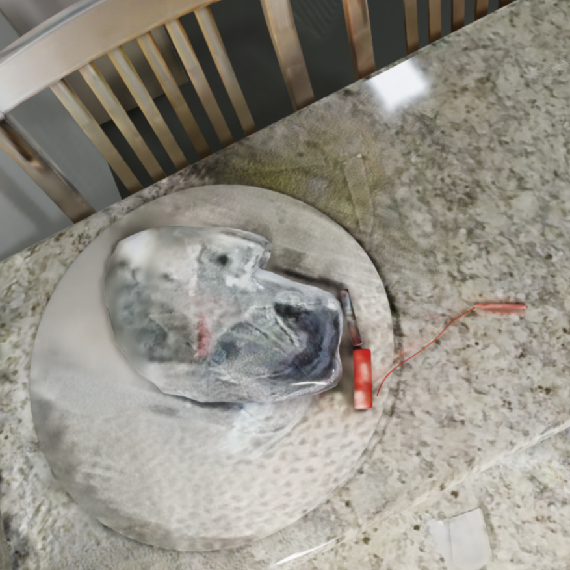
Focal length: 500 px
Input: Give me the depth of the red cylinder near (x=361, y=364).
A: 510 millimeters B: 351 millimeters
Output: A
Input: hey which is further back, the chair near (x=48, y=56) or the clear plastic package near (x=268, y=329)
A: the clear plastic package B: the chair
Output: B
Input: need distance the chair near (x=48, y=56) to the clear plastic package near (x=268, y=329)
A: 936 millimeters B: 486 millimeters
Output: B
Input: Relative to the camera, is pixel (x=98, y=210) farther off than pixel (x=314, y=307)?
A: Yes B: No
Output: A
